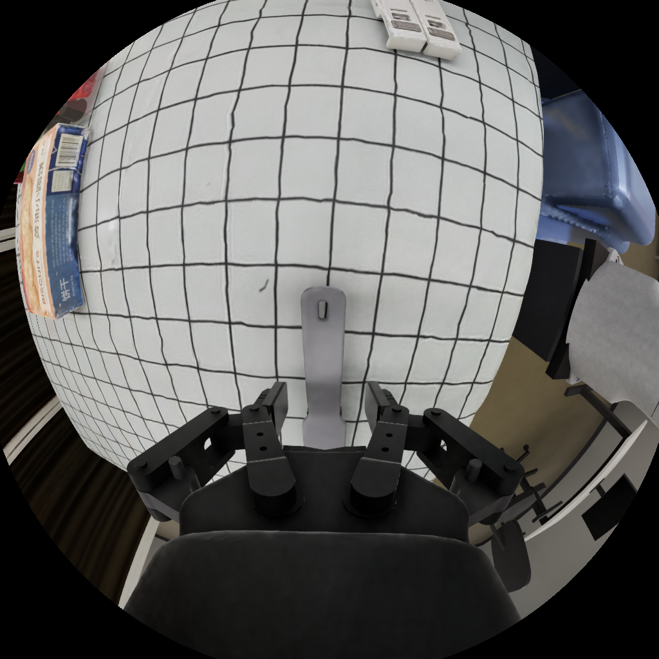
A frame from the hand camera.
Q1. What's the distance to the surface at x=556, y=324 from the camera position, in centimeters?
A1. 19 cm

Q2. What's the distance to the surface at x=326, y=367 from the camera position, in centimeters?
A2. 15 cm

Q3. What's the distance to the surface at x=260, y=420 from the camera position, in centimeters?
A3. 10 cm

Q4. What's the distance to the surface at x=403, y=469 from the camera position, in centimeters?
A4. 7 cm

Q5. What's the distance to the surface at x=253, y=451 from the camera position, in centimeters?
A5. 7 cm

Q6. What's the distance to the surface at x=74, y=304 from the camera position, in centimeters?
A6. 15 cm

